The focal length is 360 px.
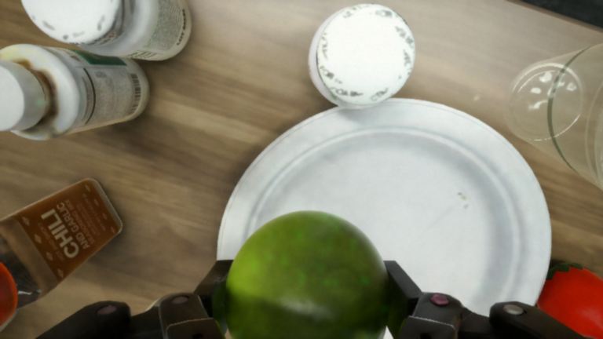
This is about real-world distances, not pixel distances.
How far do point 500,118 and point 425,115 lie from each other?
60 mm

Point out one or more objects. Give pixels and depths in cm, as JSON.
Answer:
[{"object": "red lid spice bottle", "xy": [38, 239], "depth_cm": 18.4}]

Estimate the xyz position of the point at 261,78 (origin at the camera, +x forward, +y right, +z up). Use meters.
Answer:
(0.228, -0.026, 0.058)

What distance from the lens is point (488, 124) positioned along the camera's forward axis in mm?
234

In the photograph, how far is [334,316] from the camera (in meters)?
0.108

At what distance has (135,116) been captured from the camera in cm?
23.0

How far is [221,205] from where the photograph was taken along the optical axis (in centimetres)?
25.0

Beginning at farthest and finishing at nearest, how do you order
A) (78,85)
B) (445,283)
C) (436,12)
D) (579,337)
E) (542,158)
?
(445,283)
(542,158)
(436,12)
(78,85)
(579,337)

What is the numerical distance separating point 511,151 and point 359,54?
0.131 metres

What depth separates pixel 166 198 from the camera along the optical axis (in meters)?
0.249

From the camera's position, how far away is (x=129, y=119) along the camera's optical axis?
0.230m

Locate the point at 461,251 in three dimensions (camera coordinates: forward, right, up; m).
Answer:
(0.256, 0.114, -0.058)

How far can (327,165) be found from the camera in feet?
0.790

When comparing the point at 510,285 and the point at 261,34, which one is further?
the point at 510,285

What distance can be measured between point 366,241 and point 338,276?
23 mm

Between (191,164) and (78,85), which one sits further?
(191,164)

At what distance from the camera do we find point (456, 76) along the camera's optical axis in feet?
0.743

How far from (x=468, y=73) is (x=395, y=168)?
75mm
